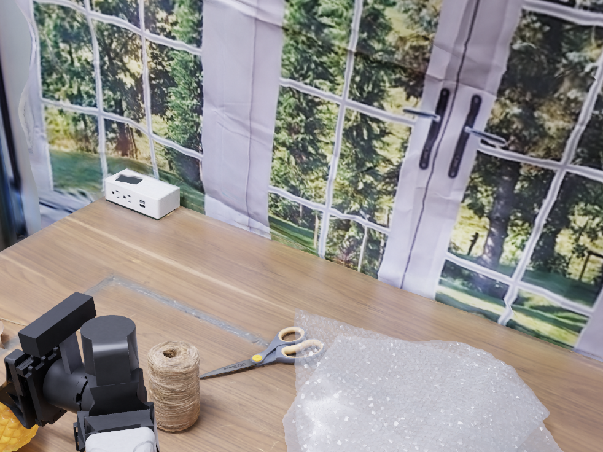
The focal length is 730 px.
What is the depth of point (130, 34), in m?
1.306
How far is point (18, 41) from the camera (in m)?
2.469
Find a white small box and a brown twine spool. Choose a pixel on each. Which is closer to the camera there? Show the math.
White small box: at (155, 193), depth ≈ 142.6 cm
Brown twine spool: at (173, 400), depth ≈ 95.2 cm
Depths: 95.2 < 142.6
Closer: brown twine spool
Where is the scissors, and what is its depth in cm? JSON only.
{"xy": [272, 355], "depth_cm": 111.2}
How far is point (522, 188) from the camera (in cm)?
107.2
